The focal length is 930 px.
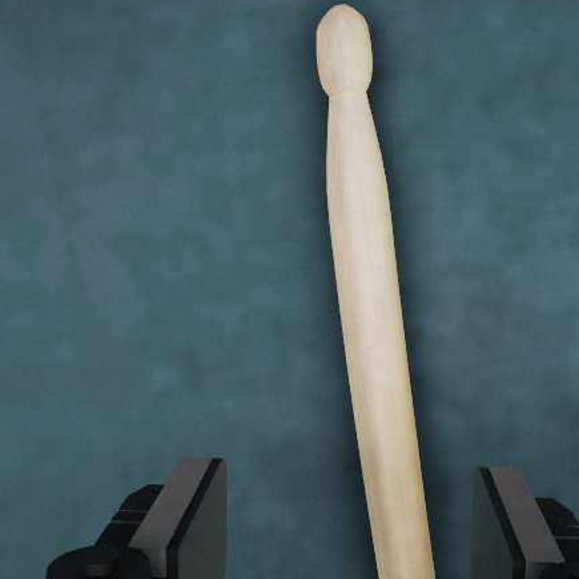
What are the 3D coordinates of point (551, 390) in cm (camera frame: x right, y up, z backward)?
(6.9, -2.6, -24.0)

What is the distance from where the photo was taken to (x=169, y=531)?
0.402ft

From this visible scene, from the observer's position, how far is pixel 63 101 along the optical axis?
0.237 metres

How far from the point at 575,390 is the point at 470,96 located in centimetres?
8.0

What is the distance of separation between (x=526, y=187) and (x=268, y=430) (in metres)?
0.092

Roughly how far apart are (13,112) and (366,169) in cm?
9.0

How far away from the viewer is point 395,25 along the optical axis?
0.228 meters

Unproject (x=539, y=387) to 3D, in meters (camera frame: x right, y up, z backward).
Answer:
(0.066, -0.026, -0.240)

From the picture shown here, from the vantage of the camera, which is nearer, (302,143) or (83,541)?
(302,143)

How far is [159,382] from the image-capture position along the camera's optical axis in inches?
9.76

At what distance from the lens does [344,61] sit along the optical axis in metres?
0.216

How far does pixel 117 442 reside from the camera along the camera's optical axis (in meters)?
0.252

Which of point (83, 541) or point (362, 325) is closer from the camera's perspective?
point (362, 325)

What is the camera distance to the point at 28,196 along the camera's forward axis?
0.242 metres

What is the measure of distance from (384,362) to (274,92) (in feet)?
0.235

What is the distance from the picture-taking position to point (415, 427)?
0.244 meters

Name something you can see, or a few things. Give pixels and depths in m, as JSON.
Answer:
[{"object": "drumstick", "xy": [373, 290], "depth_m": 0.223}]
